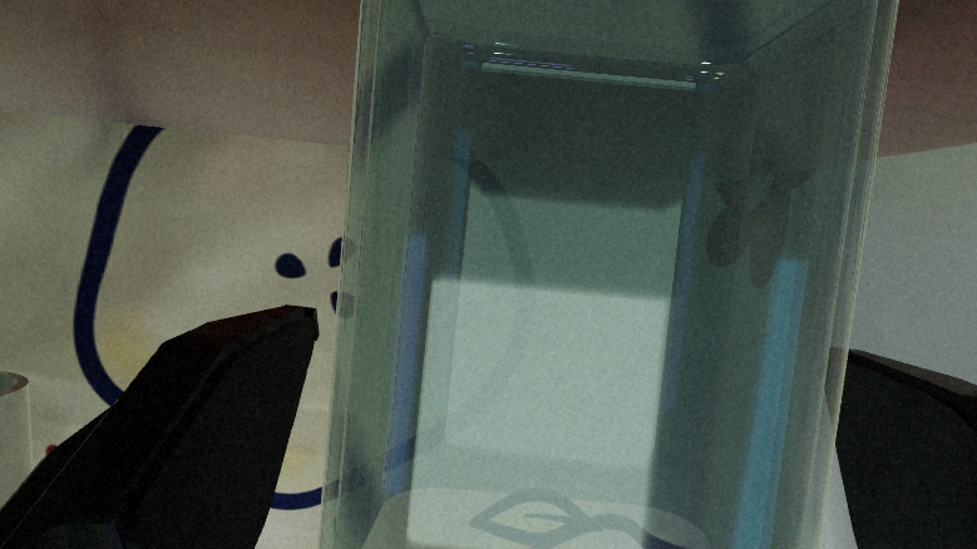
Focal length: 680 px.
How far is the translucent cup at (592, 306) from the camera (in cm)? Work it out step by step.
Physical size ~ 6.5 cm
Endpoints: (338, 282), (851, 332)
Size in pixels = sqrt((851 - 338)**2 + (332 - 282)**2) = 515 px
Depth = focal length * physical size / size in pixels = 680 * 6.5 / 515 = 8.6 cm
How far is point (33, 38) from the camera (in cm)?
18.1
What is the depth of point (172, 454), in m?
0.063
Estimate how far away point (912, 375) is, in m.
0.086
